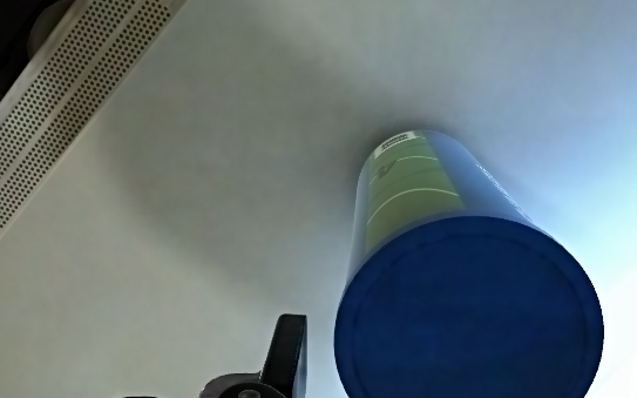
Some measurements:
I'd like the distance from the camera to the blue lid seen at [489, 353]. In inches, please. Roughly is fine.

The range from the camera to the blue lid seen at [489, 353] is 7 in.

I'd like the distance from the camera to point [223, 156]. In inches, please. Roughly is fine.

Along the camera's viewing axis, point [223, 156] is 15 in out.

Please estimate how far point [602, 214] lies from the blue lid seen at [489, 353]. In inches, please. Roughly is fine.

Point [602, 214] and the blue lid seen at [489, 353] sit about 9 in from each other.

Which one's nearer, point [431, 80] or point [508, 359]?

Comparing point [431, 80] with point [508, 359], the nearer to the camera is point [508, 359].

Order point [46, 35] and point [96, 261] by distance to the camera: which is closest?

Out of point [46, 35] and point [96, 261], closest to the camera is point [96, 261].

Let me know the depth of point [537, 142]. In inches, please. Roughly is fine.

From the viewpoint of this photo, point [537, 142] is 14 in away.

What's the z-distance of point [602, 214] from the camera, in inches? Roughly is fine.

The camera is separated from point [602, 214] by 14 in.

